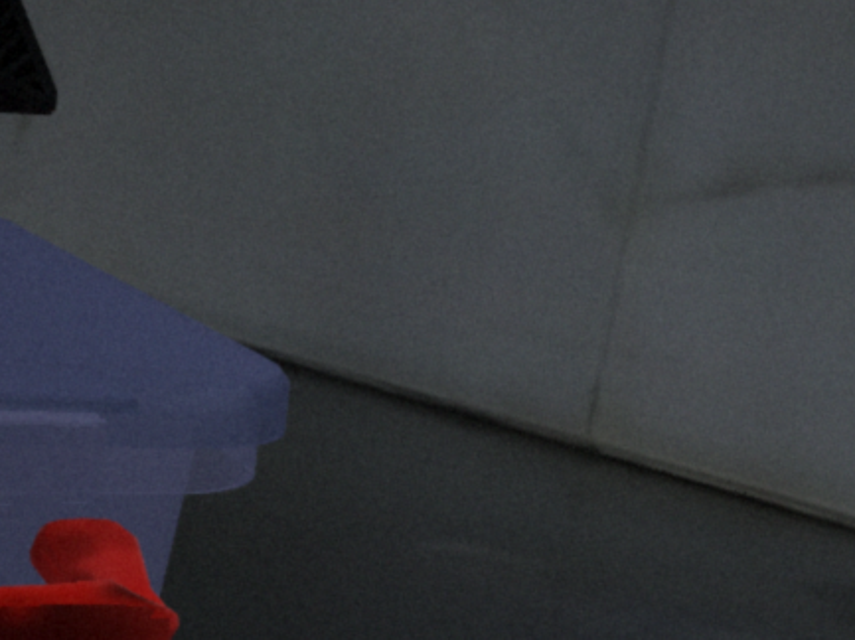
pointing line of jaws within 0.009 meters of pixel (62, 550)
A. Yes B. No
B
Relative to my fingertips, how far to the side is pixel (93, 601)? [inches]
0.6 inches right
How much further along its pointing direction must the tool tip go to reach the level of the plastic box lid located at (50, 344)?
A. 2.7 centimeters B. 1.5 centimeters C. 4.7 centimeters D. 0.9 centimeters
C
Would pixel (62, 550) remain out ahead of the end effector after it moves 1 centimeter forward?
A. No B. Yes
B
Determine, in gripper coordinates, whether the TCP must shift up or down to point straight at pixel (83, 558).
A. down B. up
A
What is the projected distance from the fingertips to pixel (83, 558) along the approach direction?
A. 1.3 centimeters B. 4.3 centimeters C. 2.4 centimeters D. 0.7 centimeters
C
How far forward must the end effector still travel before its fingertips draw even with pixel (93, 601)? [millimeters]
6 millimeters
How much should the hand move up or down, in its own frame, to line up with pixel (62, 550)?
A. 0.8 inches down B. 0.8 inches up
A
